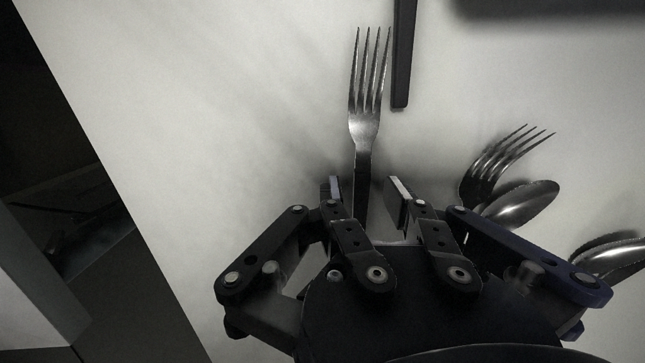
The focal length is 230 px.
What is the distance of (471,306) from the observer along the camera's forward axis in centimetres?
6.8

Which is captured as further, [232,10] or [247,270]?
[232,10]

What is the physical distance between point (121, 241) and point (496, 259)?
1.513m

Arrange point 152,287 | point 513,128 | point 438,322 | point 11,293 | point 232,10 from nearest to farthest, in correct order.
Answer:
point 438,322, point 232,10, point 513,128, point 11,293, point 152,287

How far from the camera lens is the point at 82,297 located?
1.300 m

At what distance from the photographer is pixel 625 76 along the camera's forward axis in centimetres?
13.8

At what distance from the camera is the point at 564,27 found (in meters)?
0.128

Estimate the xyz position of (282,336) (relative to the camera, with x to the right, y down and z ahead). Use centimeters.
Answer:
(-1.2, 4.7, 6.8)

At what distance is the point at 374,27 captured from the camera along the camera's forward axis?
12.8cm

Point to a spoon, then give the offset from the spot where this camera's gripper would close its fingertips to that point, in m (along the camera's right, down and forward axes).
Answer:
(520, 207), offset (0.122, 0.016, 0.004)

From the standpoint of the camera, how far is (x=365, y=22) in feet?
0.418

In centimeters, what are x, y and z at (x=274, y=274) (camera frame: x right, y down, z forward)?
(-1.7, 3.3, 8.0)

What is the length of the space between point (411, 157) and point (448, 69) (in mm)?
58

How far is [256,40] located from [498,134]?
168mm

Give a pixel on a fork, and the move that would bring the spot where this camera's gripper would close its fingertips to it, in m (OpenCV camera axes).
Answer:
(359, 129), offset (-0.005, -0.039, -0.020)

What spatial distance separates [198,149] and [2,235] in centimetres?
17.7

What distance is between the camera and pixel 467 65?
136mm

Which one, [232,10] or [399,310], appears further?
[232,10]

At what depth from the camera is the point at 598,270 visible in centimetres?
19.9
